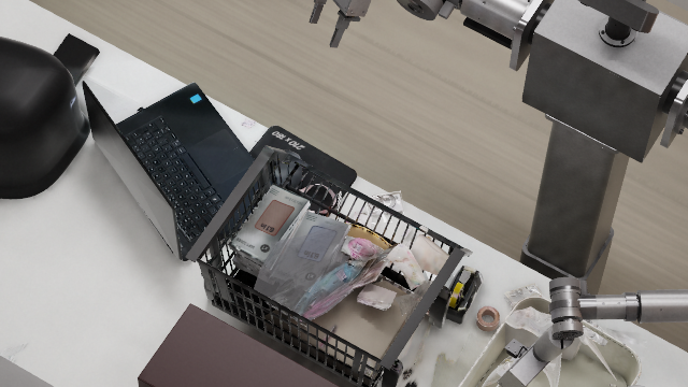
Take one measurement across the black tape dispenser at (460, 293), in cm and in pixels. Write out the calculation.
Real span ≈ 11.3 cm
Edge pixels: (449, 319), (473, 267)
Apparent span = √((473 − 449)² + (319 − 267)²) = 57 px
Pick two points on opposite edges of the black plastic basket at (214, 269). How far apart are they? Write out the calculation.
Real span ≈ 44.3 cm
Edge pixels: (216, 212), (420, 321)
Apparent span = √((420 − 216)² + (321 − 212)²) = 231 px
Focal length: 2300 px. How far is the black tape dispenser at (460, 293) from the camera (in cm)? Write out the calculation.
Depth = focal length × real span ÷ apparent span = 2300 × 11.3 ÷ 57 = 456.0 cm
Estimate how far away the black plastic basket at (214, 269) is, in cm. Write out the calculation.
Depth = focal length × real span ÷ apparent span = 2300 × 44.3 ÷ 231 = 441.1 cm
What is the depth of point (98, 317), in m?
4.540
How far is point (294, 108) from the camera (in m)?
6.104
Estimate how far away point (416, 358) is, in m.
4.516
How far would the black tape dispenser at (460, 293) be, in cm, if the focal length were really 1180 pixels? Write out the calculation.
Depth = focal length × real span ÷ apparent span = 1180 × 11.3 ÷ 57 = 233.9 cm
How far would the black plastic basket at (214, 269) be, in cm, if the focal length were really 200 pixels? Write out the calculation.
Depth = focal length × real span ÷ apparent span = 200 × 44.3 ÷ 231 = 38.4 cm
